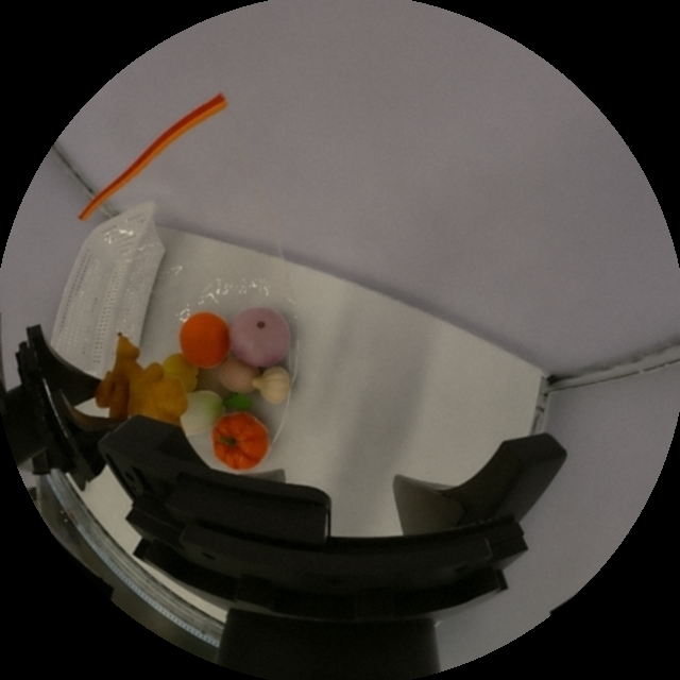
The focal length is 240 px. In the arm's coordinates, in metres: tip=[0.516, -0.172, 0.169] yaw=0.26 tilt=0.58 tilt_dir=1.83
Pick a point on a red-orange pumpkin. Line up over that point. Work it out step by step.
Red-orange pumpkin: pixel (241, 434)
Going straight down, the gripper lands at: (341, 442)
Error right in the image ≈ -0.116 m
Error up in the image ≈ 0.006 m
Image right, in the arm's axes = (cos(yaw), sin(yaw)) = (cos(0.26), sin(0.26)) = (0.966, 0.257)
Image up, in the arm's axes = (-sin(yaw), cos(yaw)) = (-0.257, 0.966)
Move = error right × image right + error up × image up = -0.116 × (0.966, 0.257) + 0.006 × (-0.257, 0.966) = (-0.114, -0.024) m
Target = tip + move = (0.516, -0.172) + (-0.114, -0.024) = (0.402, -0.196) m
Distance to move = √((-0.114)² + (-0.024)²) = 0.116 m
Lined up before moving (within 0.02 m)? 0.116 ≥ 0.02, so no
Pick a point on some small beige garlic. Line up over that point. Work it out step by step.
Small beige garlic: pixel (275, 385)
Going straight down, the gripper lands at: (341, 442)
Error right in the image ≈ -0.080 m
Error up in the image ≈ 0.069 m
Image right, in the arm's axes = (cos(yaw), sin(yaw)) = (cos(0.26), sin(0.26)) = (0.966, 0.257)
Image up, in the arm's axes = (-sin(yaw), cos(yaw)) = (-0.257, 0.966)
Move = error right × image right + error up × image up = -0.080 × (0.966, 0.257) + 0.069 × (-0.257, 0.966) = (-0.095, 0.046) m
Target = tip + move = (0.516, -0.172) + (-0.095, 0.046) = (0.421, -0.126) m
Distance to move = √((-0.095)² + 0.046²) = 0.106 m
Lined up before moving (within 0.02 m)? 0.106 ≥ 0.02, so no
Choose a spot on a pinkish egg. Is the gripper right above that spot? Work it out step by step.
Pinkish egg: pixel (230, 372)
Going straight down, the gripper lands at: (341, 442)
Error right in the image ≈ -0.140 m
Error up in the image ≈ 0.079 m
Image right, in the arm's axes = (cos(yaw), sin(yaw)) = (cos(0.26), sin(0.26)) = (0.966, 0.257)
Image up, in the arm's axes = (-sin(yaw), cos(yaw)) = (-0.257, 0.966)
Move = error right × image right + error up × image up = -0.140 × (0.966, 0.257) + 0.079 × (-0.257, 0.966) = (-0.156, 0.040) m
Target = tip + move = (0.516, -0.172) + (-0.156, 0.040) = (0.360, -0.132) m
Distance to move = √((-0.156)² + 0.040²) = 0.161 m
Lined up (within 0.02 m)? 0.161 ≥ 0.02, so no
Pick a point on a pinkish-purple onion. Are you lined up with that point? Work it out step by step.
Pinkish-purple onion: pixel (257, 328)
Going straight down, the gripper lands at: (341, 442)
Error right in the image ≈ -0.105 m
Error up in the image ≈ 0.131 m
Image right, in the arm's axes = (cos(yaw), sin(yaw)) = (cos(0.26), sin(0.26)) = (0.966, 0.257)
Image up, in the arm's axes = (-sin(yaw), cos(yaw)) = (-0.257, 0.966)
Move = error right × image right + error up × image up = -0.105 × (0.966, 0.257) + 0.131 × (-0.257, 0.966) = (-0.135, 0.100) m
Target = tip + move = (0.516, -0.172) + (-0.135, 0.100) = (0.381, -0.072) m
Distance to move = √((-0.135)² + 0.100²) = 0.168 m
Lined up (within 0.02 m)? 0.168 ≥ 0.02, so no
